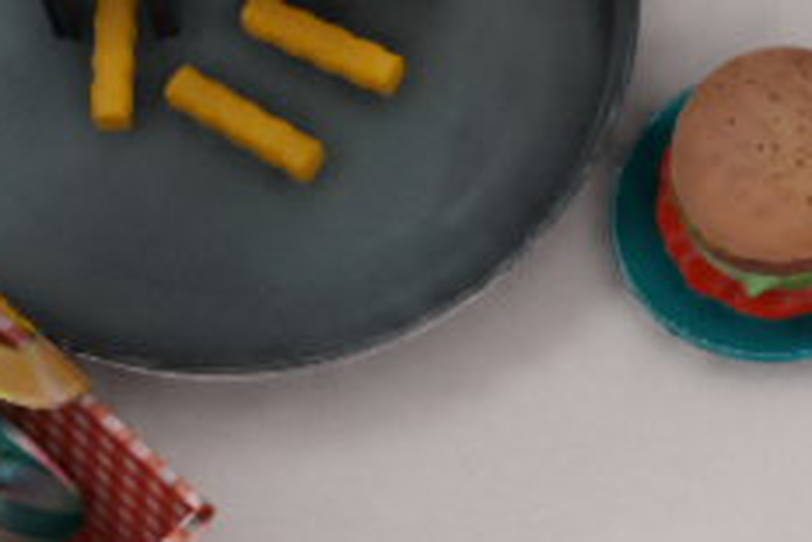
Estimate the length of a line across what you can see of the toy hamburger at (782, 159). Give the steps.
True span ~ 6.6 cm
Opposite edges: (782, 46), (782, 262)
Span in pixels = 262 - 46 = 216 px
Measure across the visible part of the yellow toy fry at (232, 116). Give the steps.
True span ~ 5.4 cm
Opposite edges: (170, 80), (318, 167)
Span in pixels = sqrt((318 - 170)**2 + (167 - 80)**2) = 172 px
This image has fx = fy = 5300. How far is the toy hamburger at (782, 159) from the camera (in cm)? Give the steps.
Distance from the camera = focal length * true span / span in pixels = 5300 * 6.6 / 216 = 161.9 cm
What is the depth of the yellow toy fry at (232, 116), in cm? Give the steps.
Distance from the camera = focal length * true span / span in pixels = 5300 * 5.4 / 172 = 166.4 cm
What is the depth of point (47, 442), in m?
1.539
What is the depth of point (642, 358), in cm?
161.4
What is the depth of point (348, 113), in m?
1.639
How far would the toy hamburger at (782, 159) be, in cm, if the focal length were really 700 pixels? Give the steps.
Distance from the camera = focal length * true span / span in pixels = 700 * 6.6 / 216 = 21.4 cm
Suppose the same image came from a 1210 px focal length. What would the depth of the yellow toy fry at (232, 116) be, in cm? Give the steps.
Distance from the camera = focal length * true span / span in pixels = 1210 * 5.4 / 172 = 38.0 cm
